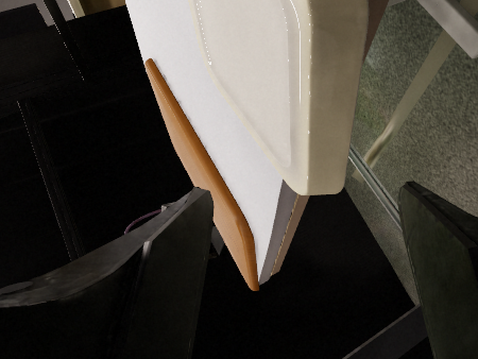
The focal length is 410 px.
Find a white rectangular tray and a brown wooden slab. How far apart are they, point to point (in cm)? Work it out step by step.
White rectangular tray: pixel (263, 47), depth ≈ 17.5 cm
Brown wooden slab: pixel (187, 141), depth ≈ 59.6 cm
Gap in the image plane ≈ 15.4 cm
Depth gap = 59.6 - 17.5 = 42.1 cm
Total distance = √(gap in the image plane² + depth gap²) = √(15.4² + 42.1²) = 44.8 cm
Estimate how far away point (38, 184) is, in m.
1.547
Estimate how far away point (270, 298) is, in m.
1.572
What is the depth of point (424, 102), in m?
1.158
